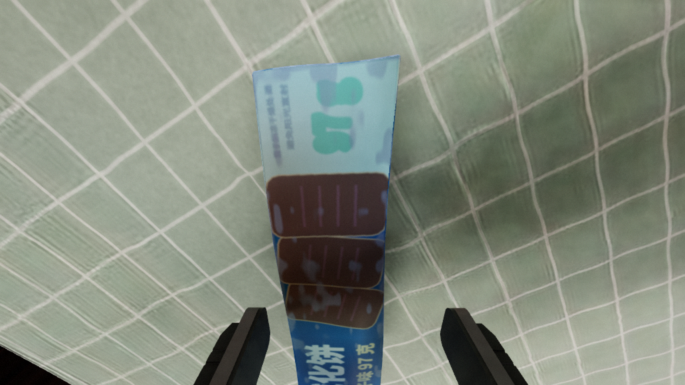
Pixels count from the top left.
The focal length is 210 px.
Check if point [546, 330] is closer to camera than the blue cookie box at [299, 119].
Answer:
Nope
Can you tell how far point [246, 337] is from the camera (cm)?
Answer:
7.7 centimeters
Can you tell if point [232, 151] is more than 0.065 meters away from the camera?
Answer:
Yep
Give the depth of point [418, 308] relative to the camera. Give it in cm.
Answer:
17.6 centimeters
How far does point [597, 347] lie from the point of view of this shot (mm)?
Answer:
197 millimeters
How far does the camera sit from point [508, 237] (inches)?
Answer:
5.9 inches
